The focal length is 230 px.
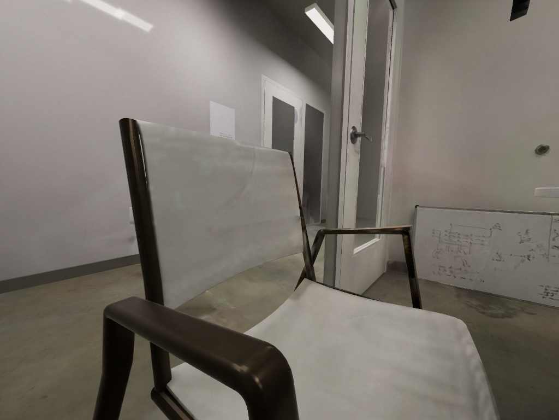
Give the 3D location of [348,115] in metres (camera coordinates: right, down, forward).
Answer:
(0.344, -0.472, 1.148)

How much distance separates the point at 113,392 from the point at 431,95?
7.515ft

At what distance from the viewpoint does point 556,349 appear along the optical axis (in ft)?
3.363

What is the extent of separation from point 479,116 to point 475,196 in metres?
0.551

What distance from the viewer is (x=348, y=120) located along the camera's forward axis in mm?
1150

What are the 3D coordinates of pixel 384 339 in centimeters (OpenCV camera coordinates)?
(19.4, 23.9, 42.7)

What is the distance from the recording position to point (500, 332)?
1.141m

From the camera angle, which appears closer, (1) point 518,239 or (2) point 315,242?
(2) point 315,242

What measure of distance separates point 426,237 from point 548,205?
0.678 metres

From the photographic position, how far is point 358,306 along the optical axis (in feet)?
1.754

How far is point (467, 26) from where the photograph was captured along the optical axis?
1.607 metres

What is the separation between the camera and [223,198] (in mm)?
451

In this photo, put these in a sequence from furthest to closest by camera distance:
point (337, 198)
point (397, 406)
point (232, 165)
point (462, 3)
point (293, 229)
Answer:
point (462, 3)
point (337, 198)
point (293, 229)
point (232, 165)
point (397, 406)

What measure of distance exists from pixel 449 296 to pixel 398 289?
0.306 metres

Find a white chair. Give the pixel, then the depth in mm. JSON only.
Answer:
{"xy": [204, 202], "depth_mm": 412}

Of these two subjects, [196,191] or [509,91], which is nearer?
[196,191]

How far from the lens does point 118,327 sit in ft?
0.883

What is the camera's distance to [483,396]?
0.306 m
